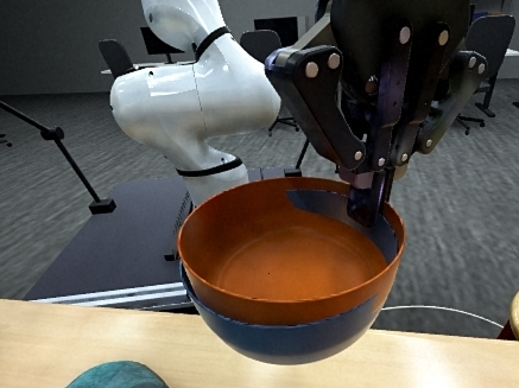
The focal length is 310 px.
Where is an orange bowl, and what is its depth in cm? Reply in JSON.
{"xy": [241, 227], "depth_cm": 21.7}
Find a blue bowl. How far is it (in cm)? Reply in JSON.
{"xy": [280, 351], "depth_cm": 13.7}
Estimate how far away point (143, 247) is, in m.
0.788
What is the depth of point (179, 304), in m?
0.660
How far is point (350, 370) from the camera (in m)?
0.279
